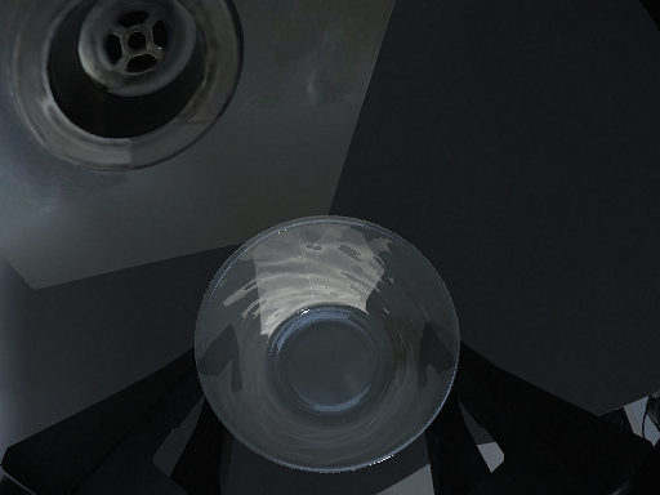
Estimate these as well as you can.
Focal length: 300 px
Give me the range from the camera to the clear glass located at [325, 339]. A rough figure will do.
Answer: approximately 15 cm
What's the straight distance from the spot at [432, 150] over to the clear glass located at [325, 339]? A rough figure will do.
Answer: approximately 11 cm
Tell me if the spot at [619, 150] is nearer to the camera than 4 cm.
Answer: no
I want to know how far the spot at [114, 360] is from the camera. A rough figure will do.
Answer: approximately 16 cm
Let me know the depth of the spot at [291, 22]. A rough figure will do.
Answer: approximately 11 cm
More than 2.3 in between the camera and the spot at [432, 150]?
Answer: yes
